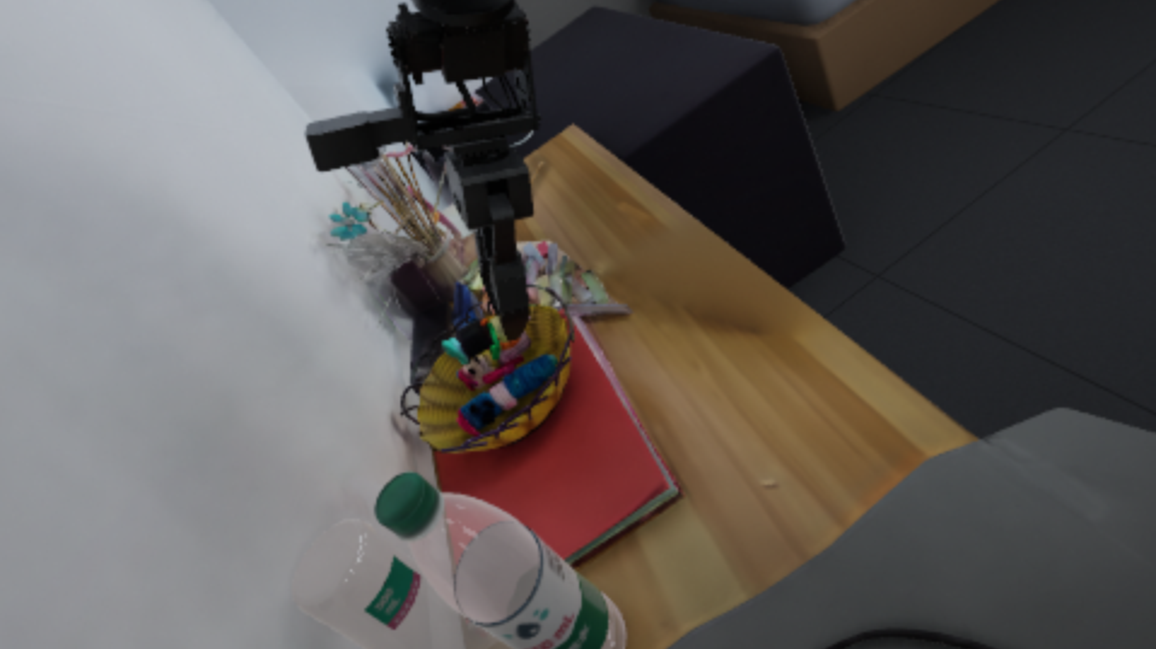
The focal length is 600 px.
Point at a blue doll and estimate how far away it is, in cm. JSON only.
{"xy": [510, 389], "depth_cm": 63.6}
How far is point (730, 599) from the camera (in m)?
0.423
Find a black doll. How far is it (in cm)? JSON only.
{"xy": [474, 334], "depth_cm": 55.9}
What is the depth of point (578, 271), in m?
0.814
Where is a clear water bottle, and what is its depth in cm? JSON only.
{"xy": [549, 599], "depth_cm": 37.3}
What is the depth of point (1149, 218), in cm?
123.4
